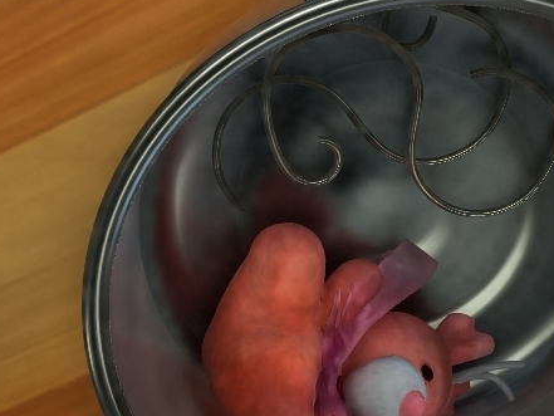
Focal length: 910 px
depth from camera for the pink plush bunny toy at (295, 363)
In cm, please. -> 19.1 cm
depth from camera for the curved metal wire at (299, 179)
In cm, please. -> 20.8 cm
depth from camera for the point at (171, 126)
In cm, please. -> 14.6 cm
depth from camera for the point at (11, 8)
In cm, please. -> 20.2 cm
depth from camera for the point at (20, 307)
In cm, please. -> 22.7 cm
depth from camera for the point at (418, 179)
In cm, please. -> 20.8 cm
